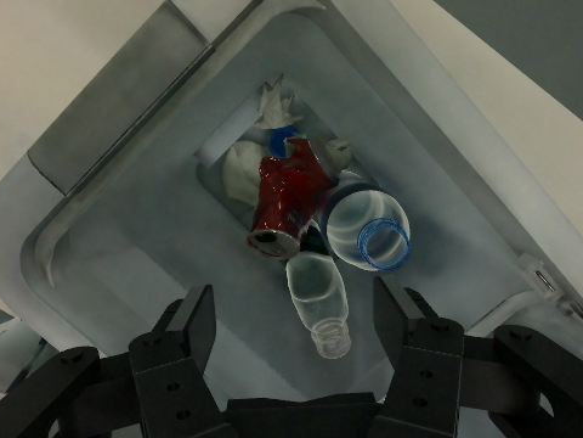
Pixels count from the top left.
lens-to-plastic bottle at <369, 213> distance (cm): 30.0
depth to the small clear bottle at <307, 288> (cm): 37.2
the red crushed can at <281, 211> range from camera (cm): 38.2
